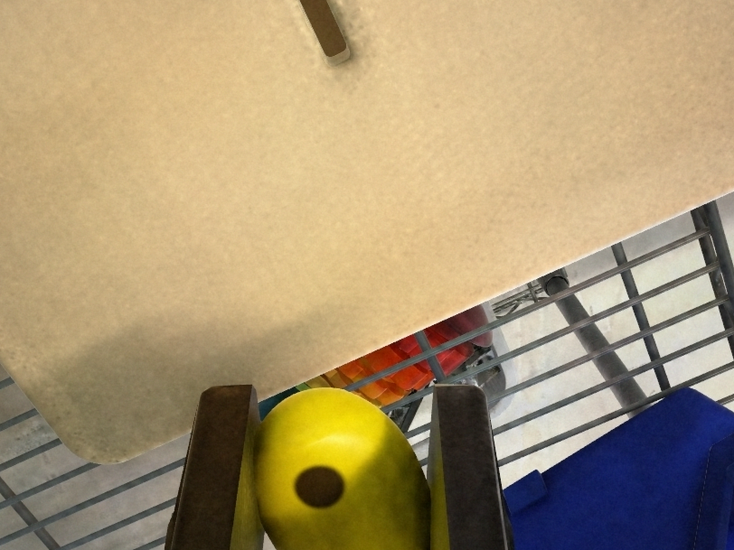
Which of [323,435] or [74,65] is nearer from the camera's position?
[323,435]

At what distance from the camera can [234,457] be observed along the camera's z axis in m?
0.094

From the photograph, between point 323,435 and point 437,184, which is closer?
point 323,435

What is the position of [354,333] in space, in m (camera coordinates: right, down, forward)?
(-0.002, 0.010, 0.142)

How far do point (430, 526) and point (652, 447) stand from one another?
1.047 feet

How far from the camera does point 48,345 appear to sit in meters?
0.138

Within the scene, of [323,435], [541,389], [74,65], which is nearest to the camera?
[323,435]

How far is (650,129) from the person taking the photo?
5.18 inches

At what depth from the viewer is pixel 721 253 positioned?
1.272 ft

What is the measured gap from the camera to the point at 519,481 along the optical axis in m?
0.431

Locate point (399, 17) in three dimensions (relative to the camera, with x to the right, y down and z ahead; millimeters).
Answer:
(5, -38, 121)

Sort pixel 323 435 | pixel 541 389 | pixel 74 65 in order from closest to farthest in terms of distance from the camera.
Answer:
pixel 323 435, pixel 74 65, pixel 541 389

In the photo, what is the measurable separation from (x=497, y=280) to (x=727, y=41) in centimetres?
5.1

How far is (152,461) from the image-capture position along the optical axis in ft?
4.172

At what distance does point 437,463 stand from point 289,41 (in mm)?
65

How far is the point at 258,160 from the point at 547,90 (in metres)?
0.046

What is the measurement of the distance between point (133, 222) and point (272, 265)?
2.3cm

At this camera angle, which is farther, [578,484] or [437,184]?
[578,484]

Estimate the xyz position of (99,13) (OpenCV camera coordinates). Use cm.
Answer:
(-3.8, -3.7, 11.8)

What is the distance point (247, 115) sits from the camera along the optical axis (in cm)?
12.5

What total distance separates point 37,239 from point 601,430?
1.290 m

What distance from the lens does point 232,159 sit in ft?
0.419

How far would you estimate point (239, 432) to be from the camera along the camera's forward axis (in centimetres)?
9.7
